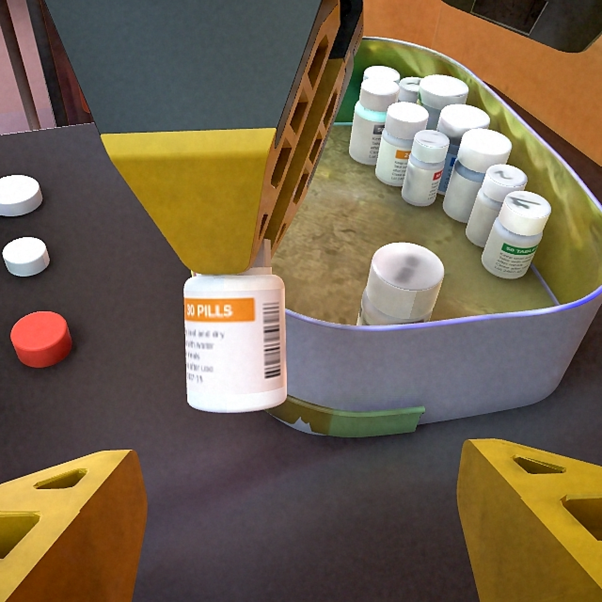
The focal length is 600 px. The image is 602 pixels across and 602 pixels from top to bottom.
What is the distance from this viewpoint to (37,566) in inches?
2.40

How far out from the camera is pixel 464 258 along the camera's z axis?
389 mm

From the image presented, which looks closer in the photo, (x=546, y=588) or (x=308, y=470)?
(x=546, y=588)

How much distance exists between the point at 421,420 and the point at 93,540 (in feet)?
0.788

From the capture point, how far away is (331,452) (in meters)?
0.286

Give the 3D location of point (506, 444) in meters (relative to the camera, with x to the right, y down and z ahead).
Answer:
(0.030, 0.021, 0.088)

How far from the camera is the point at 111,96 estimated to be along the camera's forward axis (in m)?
0.119

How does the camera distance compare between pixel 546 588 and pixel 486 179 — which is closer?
pixel 546 588

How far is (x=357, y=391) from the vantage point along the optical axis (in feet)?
0.883

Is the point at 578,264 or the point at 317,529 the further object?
the point at 578,264

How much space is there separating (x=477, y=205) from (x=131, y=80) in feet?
0.998

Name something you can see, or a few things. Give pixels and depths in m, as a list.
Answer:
- white bottle (244, 372): 0.143 m
- standing bottle (522, 210): 0.347 m

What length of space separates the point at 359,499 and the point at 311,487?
2.2 cm

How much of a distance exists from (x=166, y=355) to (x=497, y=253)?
0.675 ft

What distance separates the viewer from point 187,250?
13.9cm

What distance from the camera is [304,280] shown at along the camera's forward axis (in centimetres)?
36.3

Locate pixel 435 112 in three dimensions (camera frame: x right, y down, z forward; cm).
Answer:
(9.5, -13.4, 42.8)

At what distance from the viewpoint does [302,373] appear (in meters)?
0.264
